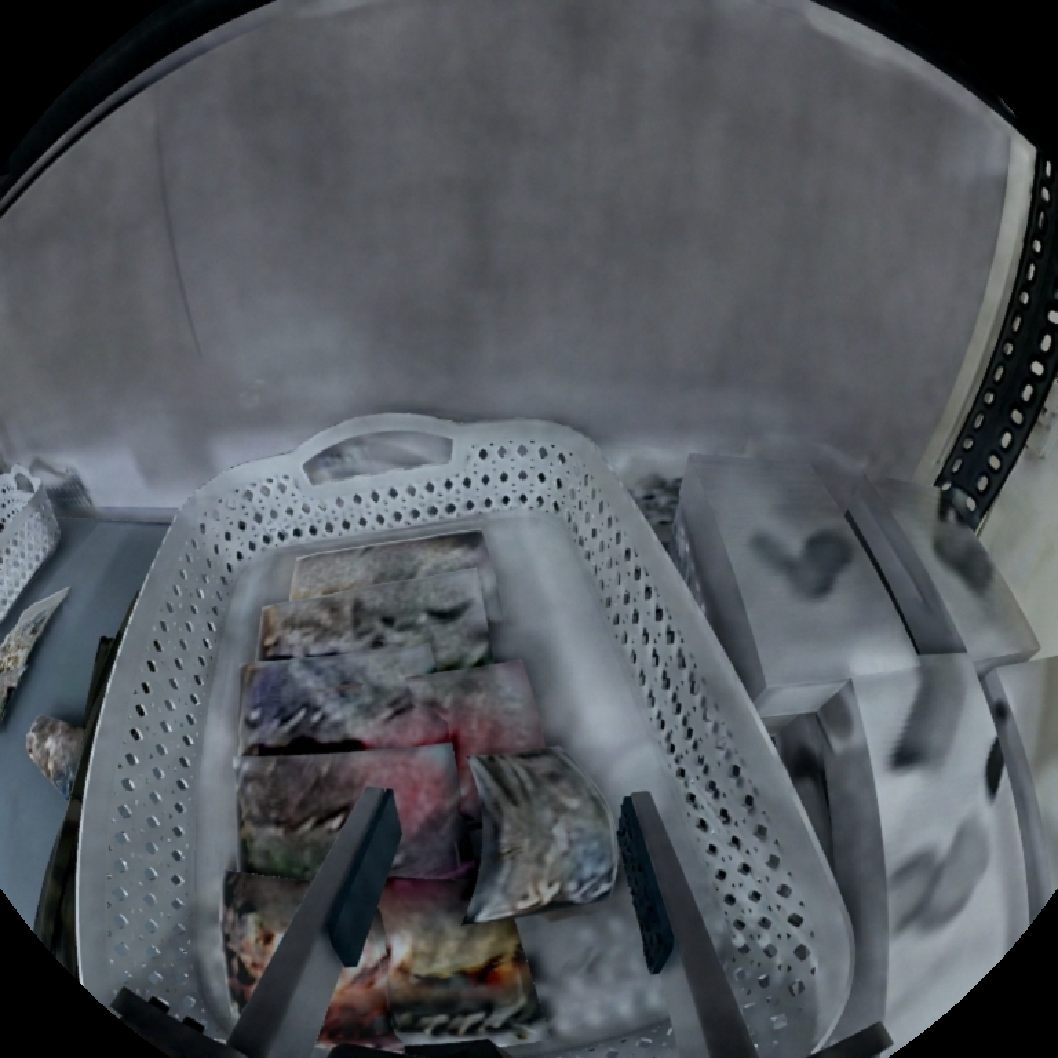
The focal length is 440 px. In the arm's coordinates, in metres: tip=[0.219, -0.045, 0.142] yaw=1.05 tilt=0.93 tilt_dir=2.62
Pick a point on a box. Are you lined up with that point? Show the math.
Box: at (777, 558)
Going straight down, the gripper lands at: (511, 838)
Error right in the image ≈ 0.109 m
Error up in the image ≈ 0.089 m
Image right, in the arm's axes = (cos(yaw), sin(yaw)) = (cos(1.05), sin(1.05)) = (0.498, 0.867)
Image up, in the arm's axes = (-sin(yaw), cos(yaw)) = (-0.867, 0.498)
Move = error right × image right + error up × image up = 0.109 × (0.498, 0.867) + 0.089 × (-0.867, 0.498) = (-0.023, 0.139) m
New position = tip + move = (0.219, -0.045) + (-0.023, 0.139) = (0.196, 0.094) m
Length of the move = √((-0.023)² + 0.139²) = 0.141 m
Lined up (within 0.02 m)? 0.141 ≥ 0.02, so no
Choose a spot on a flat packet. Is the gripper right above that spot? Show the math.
Flat packet: at (288, 722)
Going straight down, the gripper lands at: (511, 838)
Error right in the image ≈ -0.110 m
Error up in the image ≈ 0.044 m
Image right, in the arm's axes = (cos(yaw), sin(yaw)) = (cos(1.05), sin(1.05)) = (0.498, 0.867)
Image up, in the arm's axes = (-sin(yaw), cos(yaw)) = (-0.867, 0.498)
Move = error right × image right + error up × image up = -0.110 × (0.498, 0.867) + 0.044 × (-0.867, 0.498) = (-0.093, -0.073) m
New position = tip + move = (0.219, -0.045) + (-0.093, -0.073) = (0.126, -0.118) m
Length of the move = √((-0.093)² + (-0.073)²) = 0.118 m
Lined up (within 0.02 m)? 0.118 ≥ 0.02, so no
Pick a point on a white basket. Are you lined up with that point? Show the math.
White basket: at (550, 646)
Going straight down, the gripper lands at: (511, 838)
Error right in the image ≈ 0.017 m
Error up in the image ≈ 0.102 m
Image right, in the arm's axes = (cos(yaw), sin(yaw)) = (cos(1.05), sin(1.05)) = (0.498, 0.867)
Image up, in the arm's axes = (-sin(yaw), cos(yaw)) = (-0.867, 0.498)
Move = error right × image right + error up × image up = 0.017 × (0.498, 0.867) + 0.102 × (-0.867, 0.498) = (-0.080, 0.066) m
New position = tip + move = (0.219, -0.045) + (-0.080, 0.066) = (0.139, 0.021) m
Length of the move = √((-0.080)² + 0.066²) = 0.104 m
Lined up (within 0.02 m)? 0.104 ≥ 0.02, so no
